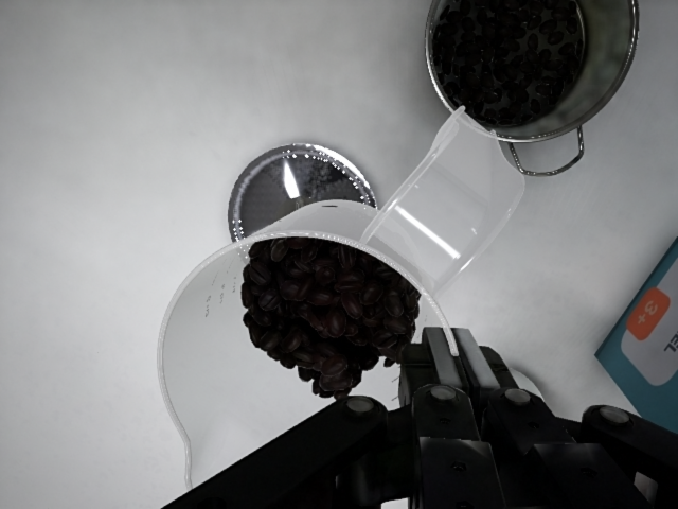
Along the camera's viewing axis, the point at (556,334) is 0.37 m out.
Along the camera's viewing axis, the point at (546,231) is 0.35 m out.
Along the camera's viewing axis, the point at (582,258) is 0.35 m out.
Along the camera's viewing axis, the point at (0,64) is 0.37 m out.
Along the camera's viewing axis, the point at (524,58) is 0.32 m out.
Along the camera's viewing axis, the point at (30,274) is 0.41 m out.
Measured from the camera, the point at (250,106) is 0.35 m away.
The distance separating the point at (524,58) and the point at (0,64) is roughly 0.33 m.
